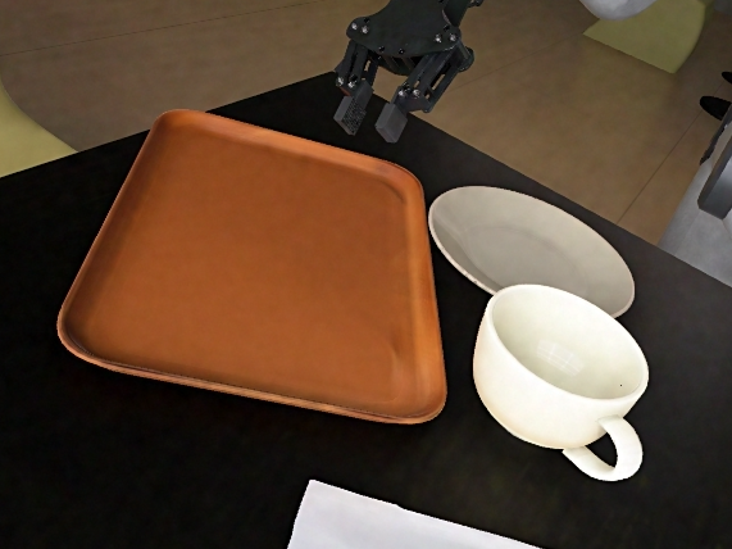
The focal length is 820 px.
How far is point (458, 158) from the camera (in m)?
0.809
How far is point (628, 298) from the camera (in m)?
0.644
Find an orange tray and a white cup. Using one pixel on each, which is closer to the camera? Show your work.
Orange tray: pixel (345, 239), depth ≈ 61.5 cm
White cup: pixel (581, 367), depth ≈ 53.4 cm
Compare the depths: 53.4 < 61.5
Closer to the camera: white cup
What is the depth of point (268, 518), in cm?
39.4
